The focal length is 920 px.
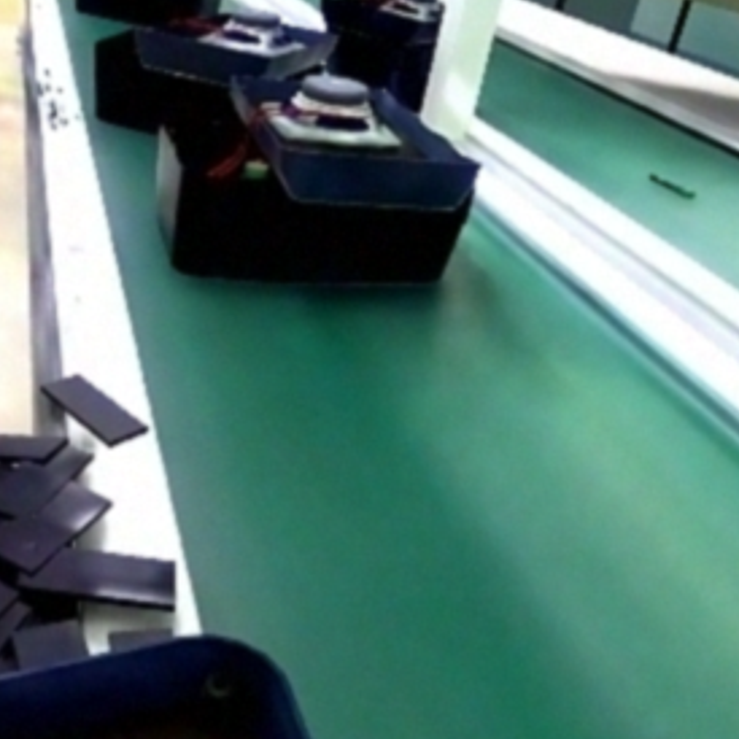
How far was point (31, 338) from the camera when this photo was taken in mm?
552

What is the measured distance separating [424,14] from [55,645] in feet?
3.54

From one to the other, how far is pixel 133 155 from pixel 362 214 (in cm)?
33.1

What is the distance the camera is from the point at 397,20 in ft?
3.67

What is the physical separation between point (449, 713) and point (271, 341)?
0.30 m

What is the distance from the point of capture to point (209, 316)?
2.080 feet

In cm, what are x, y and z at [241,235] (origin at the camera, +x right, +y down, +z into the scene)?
(-9.7, -10.0, 66.6)

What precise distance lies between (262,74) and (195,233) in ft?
0.89

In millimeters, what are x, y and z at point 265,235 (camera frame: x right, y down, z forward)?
(-79, -100, 670)

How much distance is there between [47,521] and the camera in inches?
15.12

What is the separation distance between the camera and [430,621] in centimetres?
43.2

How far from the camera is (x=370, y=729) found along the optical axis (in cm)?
37.4

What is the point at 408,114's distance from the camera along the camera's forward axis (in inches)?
30.37

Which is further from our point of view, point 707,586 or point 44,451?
point 707,586

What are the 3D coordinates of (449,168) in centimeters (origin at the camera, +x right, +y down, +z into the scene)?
(5.1, -14.0, 63.5)

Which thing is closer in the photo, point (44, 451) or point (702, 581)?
point (44, 451)

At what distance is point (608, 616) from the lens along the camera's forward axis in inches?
18.22

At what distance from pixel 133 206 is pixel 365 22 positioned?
1.669 ft

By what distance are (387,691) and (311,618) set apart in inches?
1.78

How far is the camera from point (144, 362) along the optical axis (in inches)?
22.24
